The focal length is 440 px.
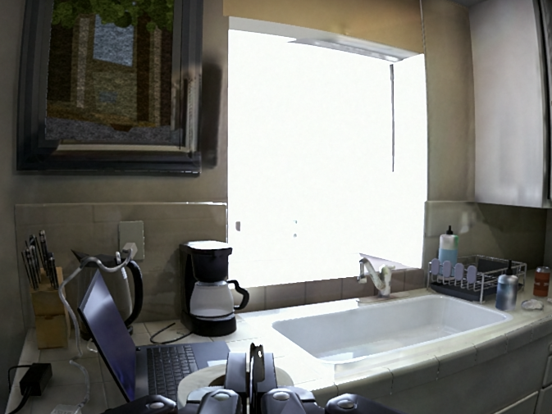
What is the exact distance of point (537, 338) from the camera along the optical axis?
1.24 metres

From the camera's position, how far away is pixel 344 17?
5.042 ft

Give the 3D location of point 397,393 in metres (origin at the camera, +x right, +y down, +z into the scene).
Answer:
(0.297, 0.441, 0.974)

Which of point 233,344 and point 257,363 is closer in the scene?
point 257,363

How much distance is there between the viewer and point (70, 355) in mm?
987

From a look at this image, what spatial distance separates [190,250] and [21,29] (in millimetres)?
841

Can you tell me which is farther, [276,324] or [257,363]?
[276,324]

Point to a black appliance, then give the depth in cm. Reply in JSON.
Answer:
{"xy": [209, 270], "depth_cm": 117.5}

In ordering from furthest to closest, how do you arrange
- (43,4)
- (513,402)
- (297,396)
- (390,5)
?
(390,5) > (513,402) > (43,4) > (297,396)

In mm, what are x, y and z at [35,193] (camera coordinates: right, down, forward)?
(-689, -50, 1151)

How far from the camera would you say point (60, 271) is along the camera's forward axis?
1.05 m

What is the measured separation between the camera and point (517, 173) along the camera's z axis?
166.1 cm

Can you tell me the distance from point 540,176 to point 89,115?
1.63m

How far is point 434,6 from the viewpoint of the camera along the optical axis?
1.74m

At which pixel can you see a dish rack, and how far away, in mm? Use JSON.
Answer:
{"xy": [465, 288], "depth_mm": 1679}

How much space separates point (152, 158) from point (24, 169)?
1.242ft

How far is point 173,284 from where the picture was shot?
1.32 m

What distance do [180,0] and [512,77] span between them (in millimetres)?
1344

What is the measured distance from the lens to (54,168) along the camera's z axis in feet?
3.79
